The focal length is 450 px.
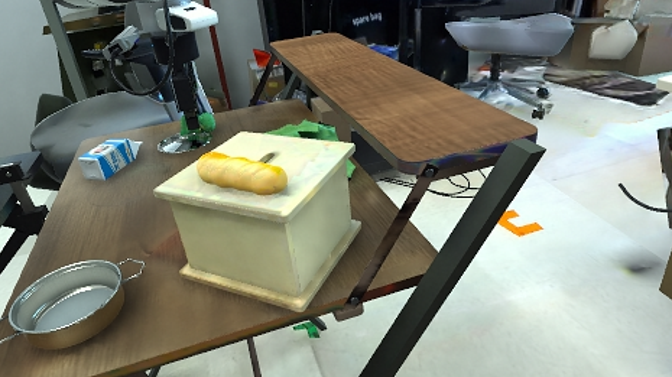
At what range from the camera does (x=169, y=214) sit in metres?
0.607

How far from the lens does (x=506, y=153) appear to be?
41.0cm

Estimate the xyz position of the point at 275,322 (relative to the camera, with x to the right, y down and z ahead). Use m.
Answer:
(-0.057, 0.125, 0.426)

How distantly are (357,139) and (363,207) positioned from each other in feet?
5.396

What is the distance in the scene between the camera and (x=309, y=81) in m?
0.653

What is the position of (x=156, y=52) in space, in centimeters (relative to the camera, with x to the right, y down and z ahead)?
(-30.5, -23.1, 75.6)

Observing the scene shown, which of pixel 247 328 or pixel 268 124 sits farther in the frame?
pixel 268 124

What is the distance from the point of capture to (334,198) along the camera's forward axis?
478 mm

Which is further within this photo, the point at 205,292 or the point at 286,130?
the point at 286,130

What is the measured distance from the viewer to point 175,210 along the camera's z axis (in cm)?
44.9

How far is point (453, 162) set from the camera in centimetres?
40.8

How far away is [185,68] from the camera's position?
769 millimetres

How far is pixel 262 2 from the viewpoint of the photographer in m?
2.509

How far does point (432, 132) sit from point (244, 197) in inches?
7.64

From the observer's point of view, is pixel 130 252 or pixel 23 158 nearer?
pixel 130 252

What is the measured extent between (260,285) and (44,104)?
1757 millimetres

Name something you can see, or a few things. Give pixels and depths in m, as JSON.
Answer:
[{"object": "yellow bread loaf", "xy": [221, 166], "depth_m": 0.416}, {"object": "steel pot lid", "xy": [191, 140], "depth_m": 0.809}, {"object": "milk carton", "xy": [97, 165], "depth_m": 0.700}, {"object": "wooden box", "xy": [276, 243], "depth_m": 0.408}]
